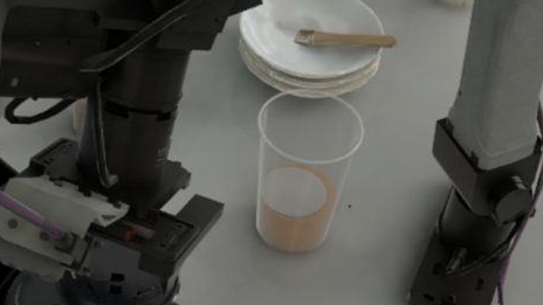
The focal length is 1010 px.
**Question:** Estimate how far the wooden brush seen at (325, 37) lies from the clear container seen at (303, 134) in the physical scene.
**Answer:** Around 20.4 cm, point to point.

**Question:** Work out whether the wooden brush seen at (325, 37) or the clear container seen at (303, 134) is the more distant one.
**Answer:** The wooden brush, by depth.

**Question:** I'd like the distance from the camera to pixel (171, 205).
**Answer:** I'd estimate 97.1 cm.

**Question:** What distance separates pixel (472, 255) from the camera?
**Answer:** The camera is 92.3 cm from pixel (472, 255).

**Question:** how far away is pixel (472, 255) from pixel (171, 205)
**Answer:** Straight line: 28.7 cm.

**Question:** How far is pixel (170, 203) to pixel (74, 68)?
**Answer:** The distance is about 41.0 cm.

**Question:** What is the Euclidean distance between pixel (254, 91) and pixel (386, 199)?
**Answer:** Just about 19.8 cm.

